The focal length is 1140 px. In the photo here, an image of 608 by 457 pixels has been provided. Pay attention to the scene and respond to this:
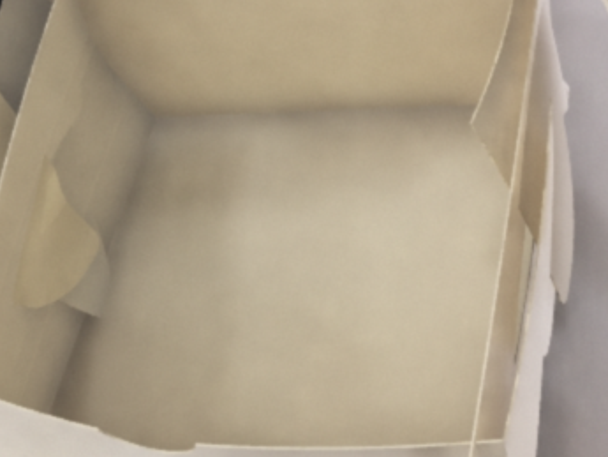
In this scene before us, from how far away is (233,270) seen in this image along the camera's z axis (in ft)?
1.034

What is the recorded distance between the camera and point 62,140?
0.306 meters

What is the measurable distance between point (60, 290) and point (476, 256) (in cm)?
11.0

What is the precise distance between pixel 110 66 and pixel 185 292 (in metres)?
0.071

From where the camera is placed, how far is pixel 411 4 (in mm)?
286

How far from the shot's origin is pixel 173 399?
299 mm

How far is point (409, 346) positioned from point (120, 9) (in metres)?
0.117

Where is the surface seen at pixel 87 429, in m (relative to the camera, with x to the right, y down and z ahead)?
(-0.040, 0.037, 0.213)

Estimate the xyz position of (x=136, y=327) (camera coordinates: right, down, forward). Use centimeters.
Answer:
(-4.6, 2.7, 31.4)

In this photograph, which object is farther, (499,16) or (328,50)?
(328,50)

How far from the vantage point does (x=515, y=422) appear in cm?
20.4

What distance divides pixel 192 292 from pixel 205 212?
2.6 cm

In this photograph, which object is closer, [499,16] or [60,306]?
[499,16]

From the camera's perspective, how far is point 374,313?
0.297 m

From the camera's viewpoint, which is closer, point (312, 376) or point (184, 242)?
point (312, 376)

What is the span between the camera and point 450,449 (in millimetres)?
197

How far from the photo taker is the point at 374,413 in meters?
0.283
